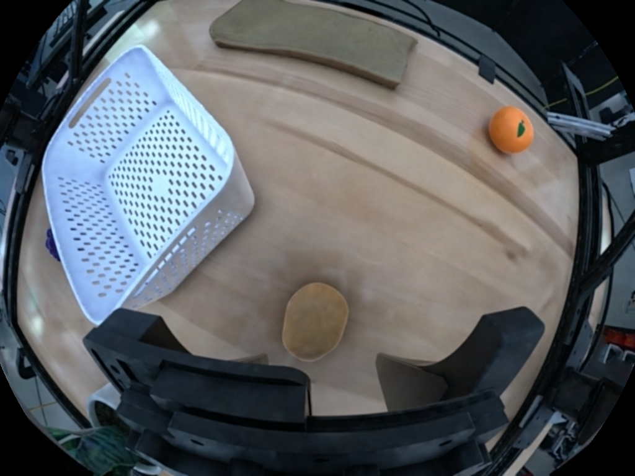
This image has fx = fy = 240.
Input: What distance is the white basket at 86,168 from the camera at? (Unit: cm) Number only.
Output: 15.9
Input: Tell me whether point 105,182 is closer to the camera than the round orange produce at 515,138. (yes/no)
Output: No
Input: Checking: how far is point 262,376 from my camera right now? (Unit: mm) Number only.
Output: 35
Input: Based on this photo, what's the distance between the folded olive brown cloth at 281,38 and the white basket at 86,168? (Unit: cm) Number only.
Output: 25.9
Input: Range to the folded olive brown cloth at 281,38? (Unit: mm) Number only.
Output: 193
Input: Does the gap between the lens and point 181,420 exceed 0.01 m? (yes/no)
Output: Yes
